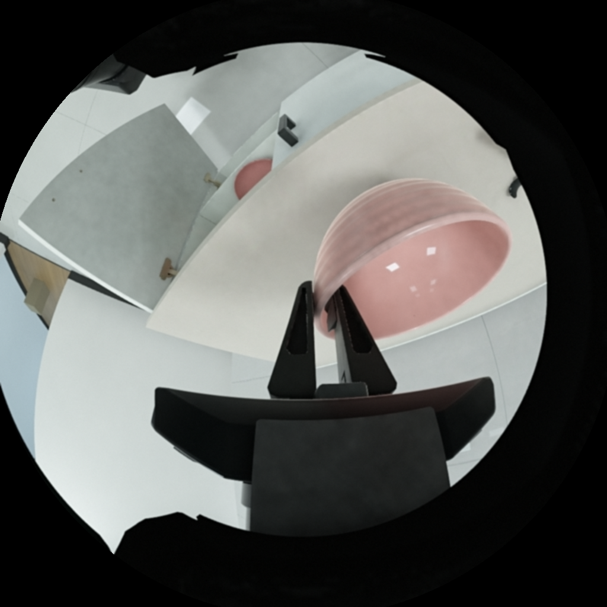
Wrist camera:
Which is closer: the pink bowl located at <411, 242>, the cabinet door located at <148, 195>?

the pink bowl

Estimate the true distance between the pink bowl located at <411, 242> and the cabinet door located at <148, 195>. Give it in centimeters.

approx. 57.8 cm

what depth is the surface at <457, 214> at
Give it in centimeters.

approx. 6.2 cm

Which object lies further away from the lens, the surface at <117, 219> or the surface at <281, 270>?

the surface at <117, 219>

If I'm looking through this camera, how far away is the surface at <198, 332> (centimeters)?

approx. 43.8 cm

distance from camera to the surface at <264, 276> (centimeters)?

approx. 27.9 cm

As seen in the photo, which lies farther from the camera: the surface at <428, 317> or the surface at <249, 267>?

the surface at <249, 267>

